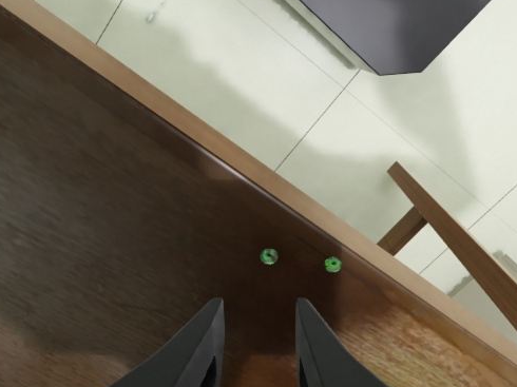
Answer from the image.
[INFO] pixel (199, 249) lateral position vs fingertips: left by 0.021 m
[INFO] fingertips to pixel (274, 227): right by 0.004 m, then up by 0.017 m, then forward by 0.022 m
[INFO] forward distance from the gripper tips along the gripper's axis to pixel (199, 249): 0.023 m
